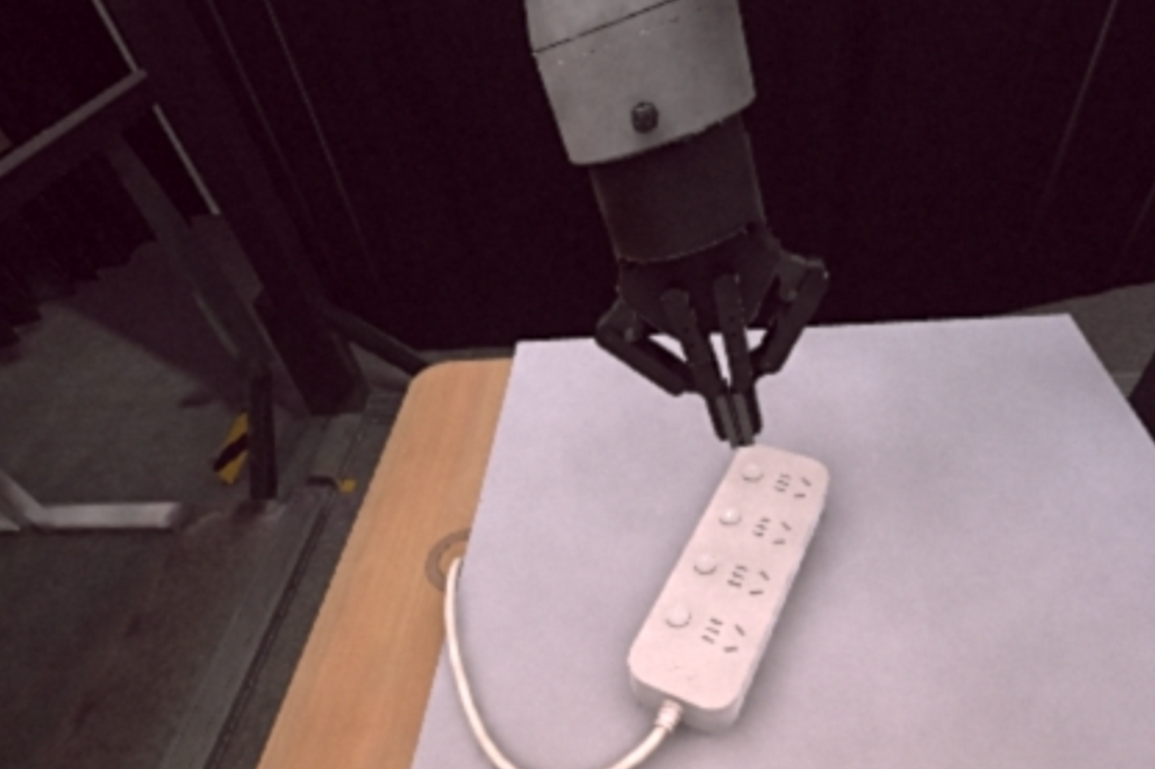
i wonder if the white power strip at (681, 634) is wider than 0.04m -> Yep
